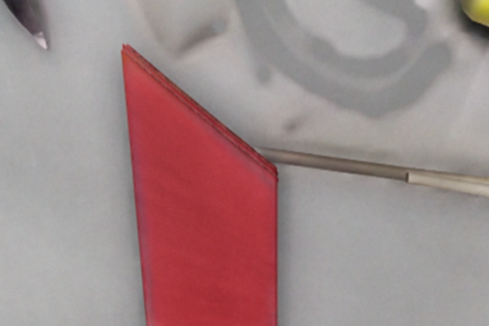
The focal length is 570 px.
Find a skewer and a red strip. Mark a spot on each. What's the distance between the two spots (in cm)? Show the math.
Skewer: at (419, 179), depth: about 13.5 cm
Red strip: at (192, 211), depth: about 13.3 cm
Difference across the image: about 5.4 cm
Depth difference = 13.5 - 13.3 = 0.2 cm
Straight-line distance = sqrt(difference across the image^2 + depth difference^2) = sqrt(5.4^2 + 0.2^2) = 5.4 cm
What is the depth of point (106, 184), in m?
0.143
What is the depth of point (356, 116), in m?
0.138
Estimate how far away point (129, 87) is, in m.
0.123
